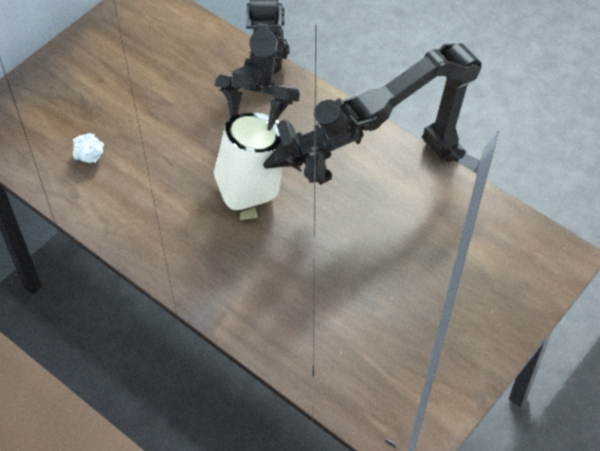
The Euclidean distance from the white bin at <260, 184> to the crumpled paper at <85, 143> measures 0.4m.
distance from point <206, 69> to point <21, 187> is roughly 0.6m
The crumpled paper at <85, 143> is at a depth of 2.6m.
In this image, the depth of point <103, 104> is roughly 2.7m.
